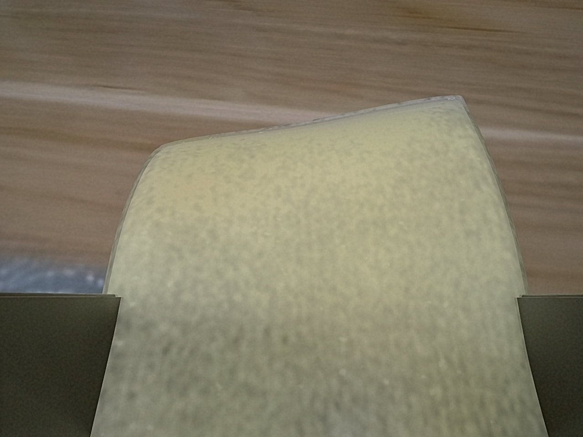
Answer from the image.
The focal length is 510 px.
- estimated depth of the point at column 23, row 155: 0.21 m
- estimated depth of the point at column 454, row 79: 0.25 m
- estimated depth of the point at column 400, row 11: 0.28 m
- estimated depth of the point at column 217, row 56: 0.26 m
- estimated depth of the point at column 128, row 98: 0.24 m
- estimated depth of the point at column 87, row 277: 0.18 m
